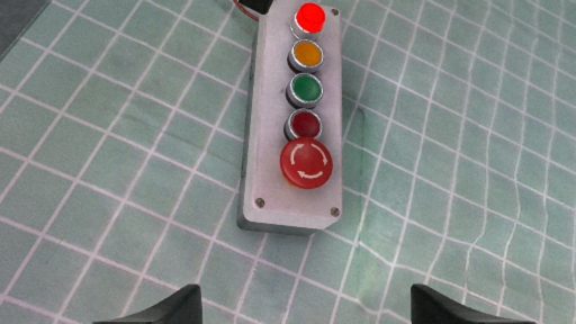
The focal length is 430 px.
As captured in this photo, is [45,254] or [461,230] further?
[461,230]

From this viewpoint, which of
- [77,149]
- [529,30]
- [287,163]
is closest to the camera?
[287,163]

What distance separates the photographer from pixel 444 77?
46.9cm

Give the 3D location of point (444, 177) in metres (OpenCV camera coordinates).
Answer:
(0.153, 0.015, 0.421)

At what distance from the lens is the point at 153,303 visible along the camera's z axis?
1.012 feet

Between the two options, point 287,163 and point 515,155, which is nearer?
point 287,163

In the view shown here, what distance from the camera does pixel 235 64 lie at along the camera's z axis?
1.309 ft

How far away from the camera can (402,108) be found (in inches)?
17.19

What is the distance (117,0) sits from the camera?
388mm

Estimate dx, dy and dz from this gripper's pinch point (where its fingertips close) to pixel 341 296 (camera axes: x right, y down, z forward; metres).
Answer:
(0.035, 0.040, 0.140)

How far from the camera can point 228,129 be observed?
0.374m

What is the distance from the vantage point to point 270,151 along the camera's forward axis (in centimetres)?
30.7

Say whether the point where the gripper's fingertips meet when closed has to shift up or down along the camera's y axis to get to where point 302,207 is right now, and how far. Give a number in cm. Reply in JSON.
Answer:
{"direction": "up", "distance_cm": 3.8}

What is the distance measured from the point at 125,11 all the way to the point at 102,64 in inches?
2.31

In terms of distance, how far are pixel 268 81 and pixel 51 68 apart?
0.178m

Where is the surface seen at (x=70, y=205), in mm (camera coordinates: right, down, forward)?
(-159, 32, 316)

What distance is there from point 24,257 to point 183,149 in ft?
0.445

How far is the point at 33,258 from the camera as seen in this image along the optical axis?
297 mm

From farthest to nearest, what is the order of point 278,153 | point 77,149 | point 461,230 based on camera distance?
1. point 461,230
2. point 77,149
3. point 278,153

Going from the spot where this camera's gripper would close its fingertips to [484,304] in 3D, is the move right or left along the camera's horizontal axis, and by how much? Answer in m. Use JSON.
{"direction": "right", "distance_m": 0.166}

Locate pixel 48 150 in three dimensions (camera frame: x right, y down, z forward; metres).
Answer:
(-0.180, -0.009, 0.325)

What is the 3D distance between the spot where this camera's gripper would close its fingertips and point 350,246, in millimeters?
164

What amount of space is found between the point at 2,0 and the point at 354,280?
1253 mm

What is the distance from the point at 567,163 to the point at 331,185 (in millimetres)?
321

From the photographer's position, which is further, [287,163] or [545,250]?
[545,250]

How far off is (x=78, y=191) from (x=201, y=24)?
0.188m

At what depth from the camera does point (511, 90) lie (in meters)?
0.491
